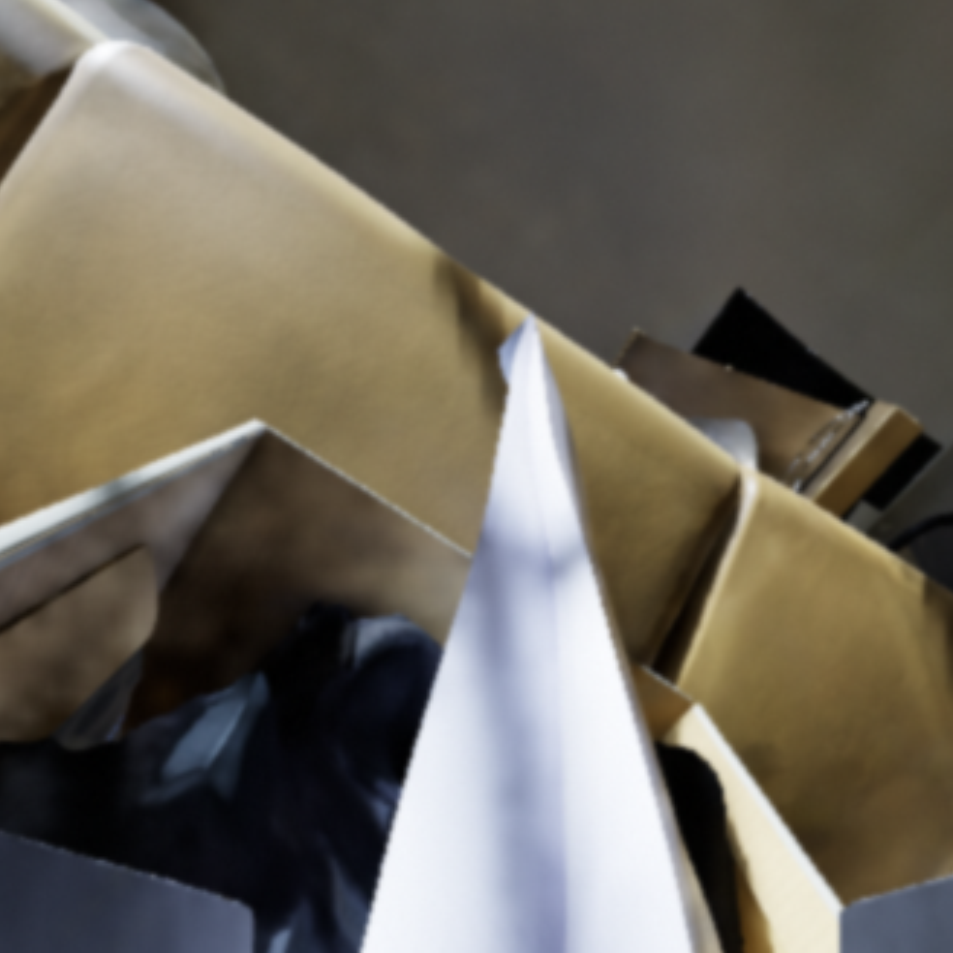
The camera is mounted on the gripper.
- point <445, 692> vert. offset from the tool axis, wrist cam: 1.6 cm up
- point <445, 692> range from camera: 11.2 cm
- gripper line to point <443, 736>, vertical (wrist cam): 0.9 cm up
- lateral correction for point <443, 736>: Left
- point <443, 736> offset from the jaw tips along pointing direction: 4.2 cm
